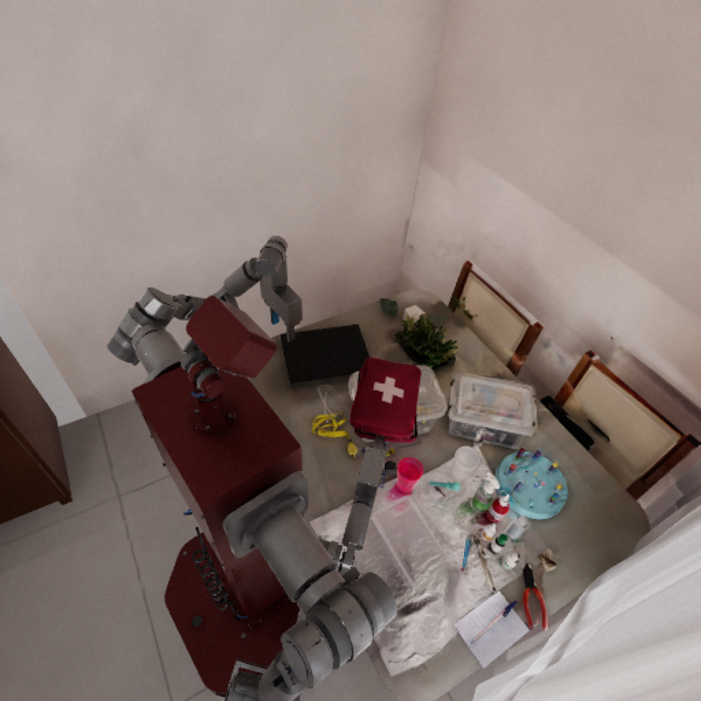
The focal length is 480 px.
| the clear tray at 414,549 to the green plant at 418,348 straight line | 0.61 m |
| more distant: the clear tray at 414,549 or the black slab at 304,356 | the black slab |
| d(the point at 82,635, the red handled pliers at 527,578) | 1.50 m |
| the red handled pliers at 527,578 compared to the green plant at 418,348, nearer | the red handled pliers |
